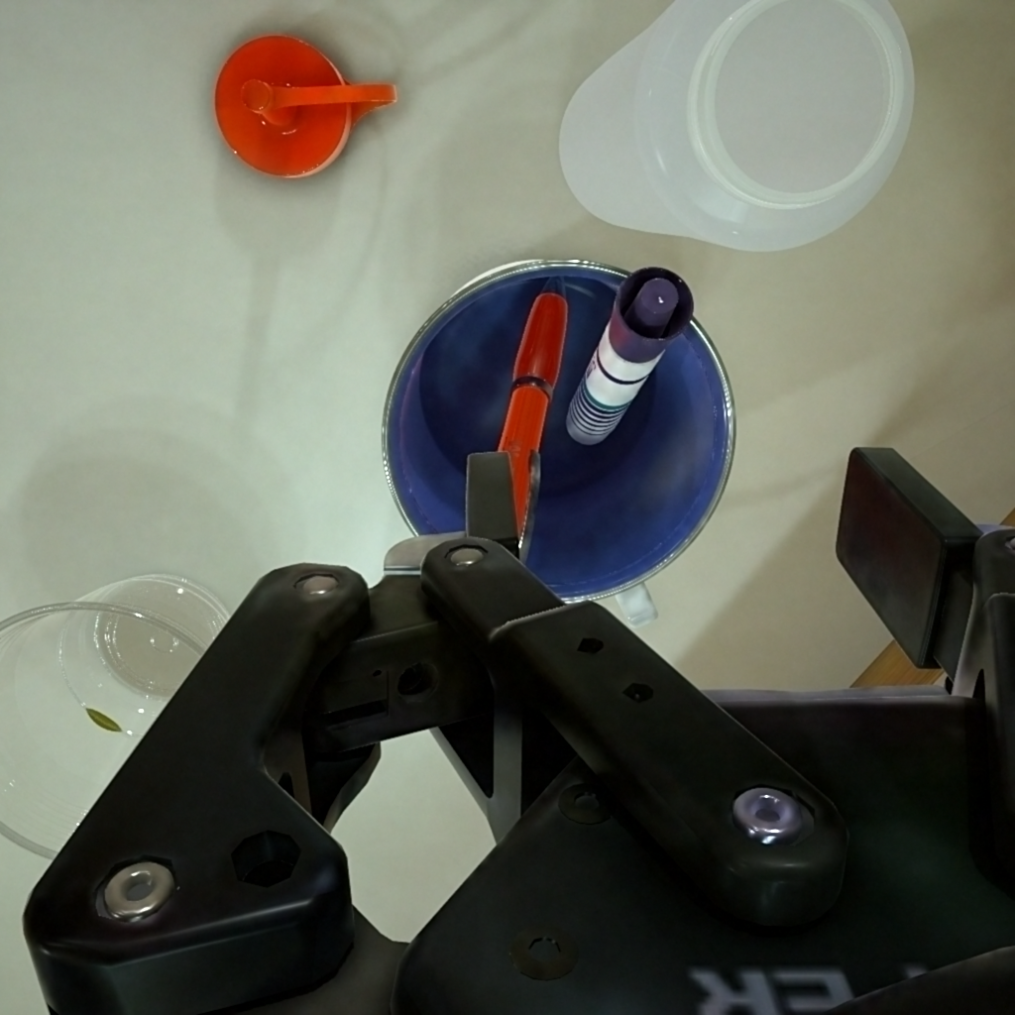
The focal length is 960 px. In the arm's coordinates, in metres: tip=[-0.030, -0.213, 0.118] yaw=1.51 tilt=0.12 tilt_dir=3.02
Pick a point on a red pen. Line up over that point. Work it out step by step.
Red pen: at (543, 349)
Going straight down, the gripper lands at: (591, 376)
Offset right in the picture ≈ -0.011 m
Offset up in the picture ≈ 0.004 m
Picture right, in the arm's axes = (cos(yaw), sin(yaw)) = (cos(1.51), sin(1.51)) = (0.061, 0.998)
Picture up, in the arm's axes = (-sin(yaw), cos(yaw)) = (-0.998, 0.061)
Move = offset right * picture right + offset up * picture up = -0.011 * (0.061, 0.998) + 0.004 * (-0.998, 0.061) = (-0.005, -0.011) m
Target = tip + move = (-0.030, -0.213) + (-0.005, -0.011) = (-0.035, -0.224) m
Distance to move = sqrt((-0.005)^2 + (-0.011)^2) = 0.012 m
Already lined up (within 0.02 m)? 0.012 < 0.02, so yes
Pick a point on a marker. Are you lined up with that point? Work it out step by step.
Marker: at (611, 389)
Going straight down, the gripper lands at: (591, 376)
Offset right in the picture ≈ 0.005 m
Offset up in the picture ≈ -0.002 m
Picture right, in the arm's axes = (cos(yaw), sin(yaw)) = (cos(1.51), sin(1.51)) = (0.061, 0.998)
Picture up, in the arm's axes = (-sin(yaw), cos(yaw)) = (-0.998, 0.061)
Move = offset right * picture right + offset up * picture up = 0.005 * (0.061, 0.998) + (-0.002) * (-0.998, 0.061) = (0.002, 0.005) m
Target = tip + move = (-0.030, -0.213) + (0.002, 0.005) = (-0.028, -0.208) m
Distance to move = sqrt(0.002^2 + 0.005^2) = 0.005 m
Lined up (within 0.02 m)? 0.005 < 0.02, so yes
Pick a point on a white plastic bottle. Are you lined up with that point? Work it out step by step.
White plastic bottle: at (706, 161)
Going straight down, the gripper lands at: (591, 376)
Offset right in the picture ≈ 0.008 m
Offset up in the picture ≈ 0.057 m
Picture right, in the arm's axes = (cos(yaw), sin(yaw)) = (cos(1.51), sin(1.51)) = (0.061, 0.998)
Picture up, in the arm's axes = (-sin(yaw), cos(yaw)) = (-0.998, 0.061)
Move = offset right * picture right + offset up * picture up = 0.008 * (0.061, 0.998) + 0.057 * (-0.998, 0.061) = (-0.056, 0.011) m
Target = tip + move = (-0.030, -0.213) + (-0.056, 0.011) = (-0.086, -0.202) m
Distance to move = sqrt((-0.056)^2 + 0.011^2) = 0.057 m
Lined up (within 0.02 m)? 0.057 >= 0.02, so no
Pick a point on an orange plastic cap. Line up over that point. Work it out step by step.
Orange plastic cap: at (280, 121)
Going straight down, the gripper lands at: (591, 376)
Offset right in the picture ≈ -0.092 m
Offset up in the picture ≈ 0.073 m
Picture right, in the arm's axes = (cos(yaw), sin(yaw)) = (cos(1.51), sin(1.51)) = (0.061, 0.998)
Picture up, in the arm's axes = (-sin(yaw), cos(yaw)) = (-0.998, 0.061)
Move = offset right * picture right + offset up * picture up = -0.092 * (0.061, 0.998) + 0.073 * (-0.998, 0.061) = (-0.078, -0.087) m
Target = tip + move = (-0.030, -0.213) + (-0.078, -0.087) = (-0.108, -0.300) m
Distance to move = sqrt((-0.078)^2 + (-0.087)^2) = 0.117 m
Already lined up (within 0.02 m)? 0.117 >= 0.02, so no
